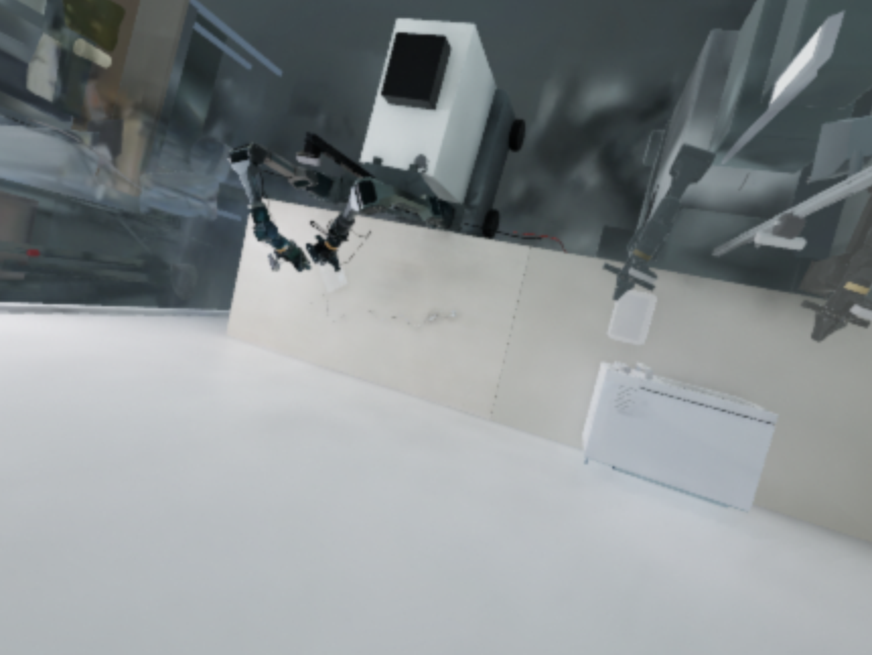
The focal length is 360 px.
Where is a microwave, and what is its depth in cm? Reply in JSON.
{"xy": [670, 439], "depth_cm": 103.4}
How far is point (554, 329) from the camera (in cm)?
137.3
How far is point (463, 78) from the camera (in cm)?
152.9
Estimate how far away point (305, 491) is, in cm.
73.1
